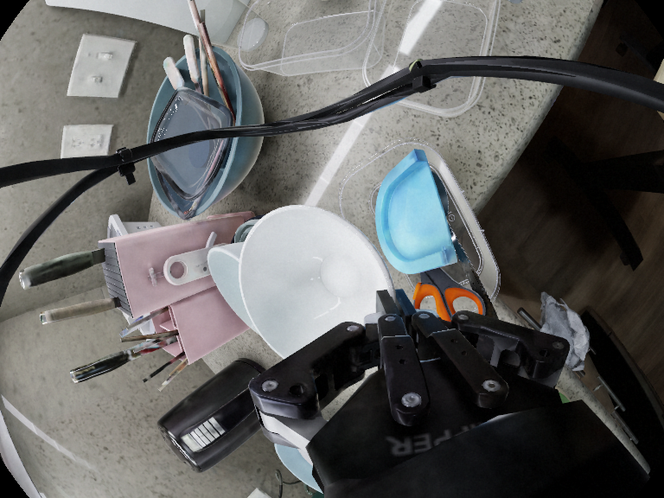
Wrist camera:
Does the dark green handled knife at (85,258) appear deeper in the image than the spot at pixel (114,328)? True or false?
False.
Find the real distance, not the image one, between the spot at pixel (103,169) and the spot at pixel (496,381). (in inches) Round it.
6 in.
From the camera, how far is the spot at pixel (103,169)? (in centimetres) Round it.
7 cm.
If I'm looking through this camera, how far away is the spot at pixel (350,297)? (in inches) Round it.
9 in.
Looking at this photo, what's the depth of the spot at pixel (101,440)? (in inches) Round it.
12 in.
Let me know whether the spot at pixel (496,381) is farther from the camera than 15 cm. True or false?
False.
